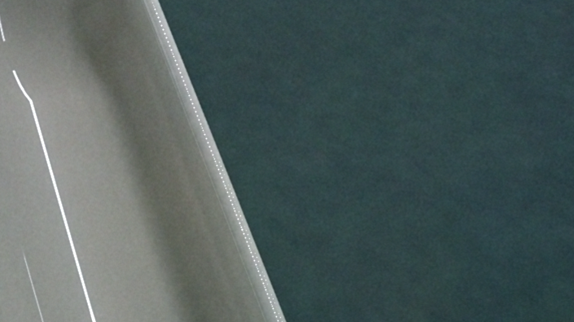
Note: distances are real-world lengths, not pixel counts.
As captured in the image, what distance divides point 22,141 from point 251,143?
10.8cm

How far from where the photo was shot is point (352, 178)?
21.0 cm

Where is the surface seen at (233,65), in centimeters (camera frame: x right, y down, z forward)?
(-1.4, -2.5, 24.1)

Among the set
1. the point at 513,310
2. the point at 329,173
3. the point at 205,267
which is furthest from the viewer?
the point at 329,173

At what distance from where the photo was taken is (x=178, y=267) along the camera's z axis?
102mm

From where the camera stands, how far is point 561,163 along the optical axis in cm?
21.3

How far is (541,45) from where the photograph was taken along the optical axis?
0.809 feet

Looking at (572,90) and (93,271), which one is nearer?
(93,271)

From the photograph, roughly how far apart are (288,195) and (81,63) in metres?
0.093

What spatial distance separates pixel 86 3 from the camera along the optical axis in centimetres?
11.9

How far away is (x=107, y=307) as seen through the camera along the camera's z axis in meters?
0.102

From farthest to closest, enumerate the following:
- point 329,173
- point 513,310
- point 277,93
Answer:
1. point 277,93
2. point 329,173
3. point 513,310

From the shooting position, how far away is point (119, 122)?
11.3 cm

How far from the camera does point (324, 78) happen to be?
0.237 m

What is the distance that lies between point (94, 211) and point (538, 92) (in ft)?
0.500

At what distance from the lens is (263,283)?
0.083 m

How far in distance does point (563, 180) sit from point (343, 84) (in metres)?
0.060

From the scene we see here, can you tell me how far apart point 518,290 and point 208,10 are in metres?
0.121

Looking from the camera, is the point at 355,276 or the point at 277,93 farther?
the point at 277,93

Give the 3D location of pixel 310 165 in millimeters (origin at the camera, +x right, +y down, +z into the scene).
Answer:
(5, 1, 213)

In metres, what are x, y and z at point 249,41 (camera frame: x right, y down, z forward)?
(-0.010, -0.032, 0.248)

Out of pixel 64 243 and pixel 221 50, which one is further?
pixel 221 50
